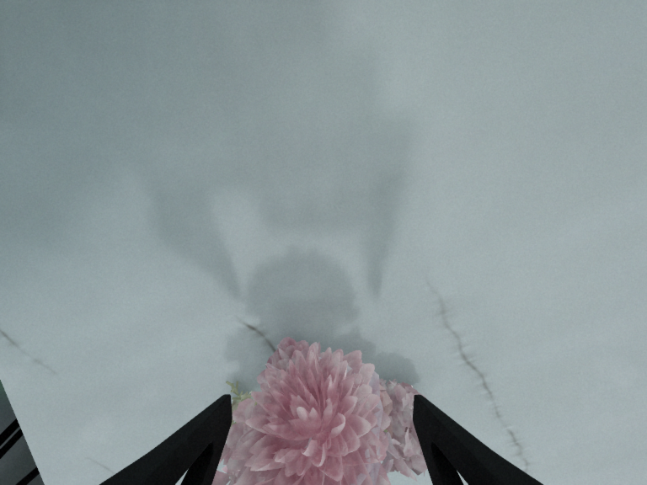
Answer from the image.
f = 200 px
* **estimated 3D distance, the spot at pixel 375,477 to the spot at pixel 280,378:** 53 mm
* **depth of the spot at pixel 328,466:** 71 mm
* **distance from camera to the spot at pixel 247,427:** 93 mm
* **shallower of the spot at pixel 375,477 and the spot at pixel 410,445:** the spot at pixel 375,477
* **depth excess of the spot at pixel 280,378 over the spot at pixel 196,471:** 32 mm
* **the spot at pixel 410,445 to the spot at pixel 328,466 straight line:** 72 mm
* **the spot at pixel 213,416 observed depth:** 73 mm
